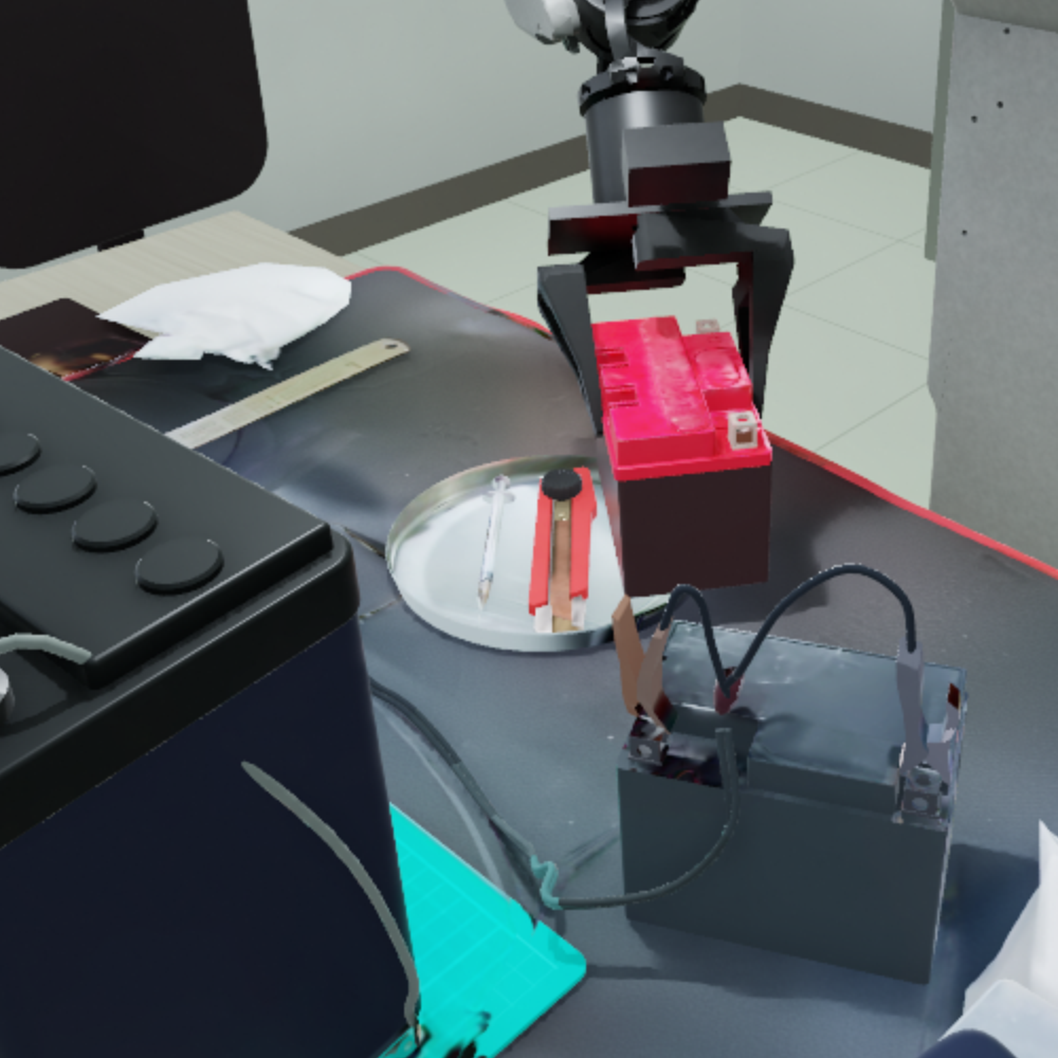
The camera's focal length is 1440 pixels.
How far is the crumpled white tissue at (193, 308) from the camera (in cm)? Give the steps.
Physical span ≈ 14.5 cm
Edge pixels: (120, 302), (327, 321)
Span in pixels = √((327 - 120)² + (321 - 302)²) = 208 px
Depth = focal length · physical span / span in pixels = 1440 · 14.5 / 208 = 100.4 cm
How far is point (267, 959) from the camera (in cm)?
41.0
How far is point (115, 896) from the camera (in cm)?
35.9
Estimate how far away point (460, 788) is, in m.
0.578
